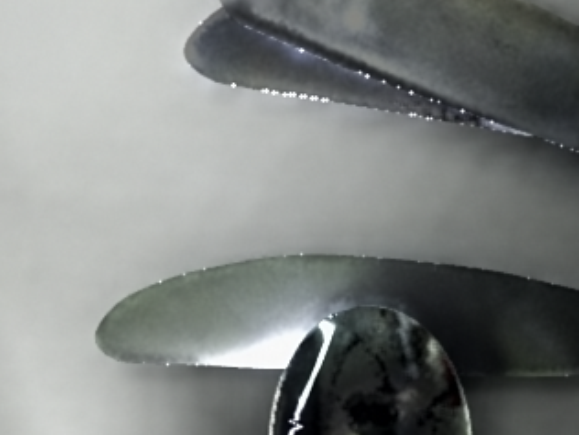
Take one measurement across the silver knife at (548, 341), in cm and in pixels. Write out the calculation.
True size ≈ 1.5 cm
Edge pixels: (547, 375), (550, 282)
Size in pixels = √((550 - 547)² + (375 - 282)²) = 93 px
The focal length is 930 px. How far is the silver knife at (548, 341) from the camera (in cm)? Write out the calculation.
Distance = focal length · true size / size in pixels = 930 · 1.5 / 93 = 15.0 cm
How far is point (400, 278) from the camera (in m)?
0.15
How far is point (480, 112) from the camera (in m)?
0.14
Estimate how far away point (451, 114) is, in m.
0.14
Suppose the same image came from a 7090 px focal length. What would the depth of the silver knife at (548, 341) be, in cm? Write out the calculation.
Distance = focal length · true size / size in pixels = 7090 · 1.5 / 93 = 114.4 cm
